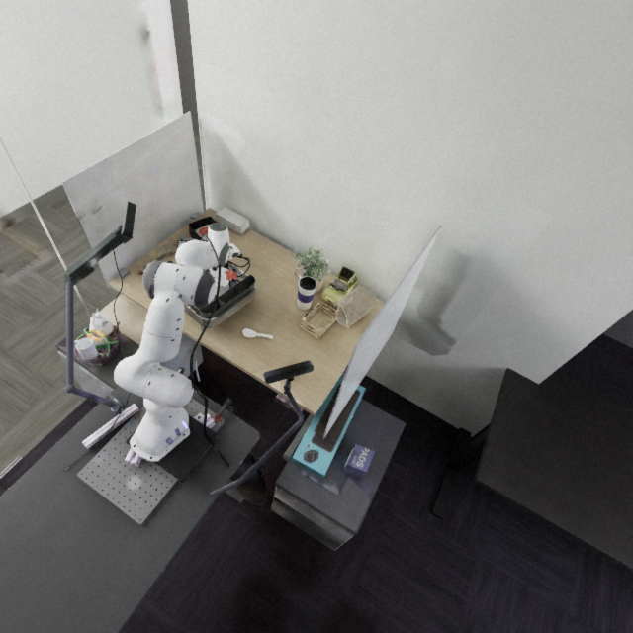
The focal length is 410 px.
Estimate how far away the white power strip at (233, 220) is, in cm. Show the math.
Physical span ~ 19.0 cm
Endpoints: (217, 211), (248, 228)
Span in pixels = sqrt((248 - 217)**2 + (228 - 211)**2) = 35 px
Distance from the camera = focal length * physical span / span in pixels = 410 * 19.0 / 35 = 222.6 cm
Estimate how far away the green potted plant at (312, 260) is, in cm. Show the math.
Physical span ~ 15.5 cm
Endpoints: (307, 251), (321, 278)
Span in pixels = sqrt((321 - 307)**2 + (278 - 251)**2) = 30 px
Distance from the camera = focal length * physical span / span in pixels = 410 * 15.5 / 30 = 211.8 cm
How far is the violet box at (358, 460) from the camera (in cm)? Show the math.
Physical span ~ 12.5 cm
Endpoints: (353, 474), (364, 447)
Span in pixels = sqrt((364 - 353)**2 + (474 - 447)**2) = 29 px
Distance from the camera = focal length * physical span / span in pixels = 410 * 12.5 / 29 = 176.7 cm
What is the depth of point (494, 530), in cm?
226.3
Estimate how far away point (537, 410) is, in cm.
190.9
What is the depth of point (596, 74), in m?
1.137
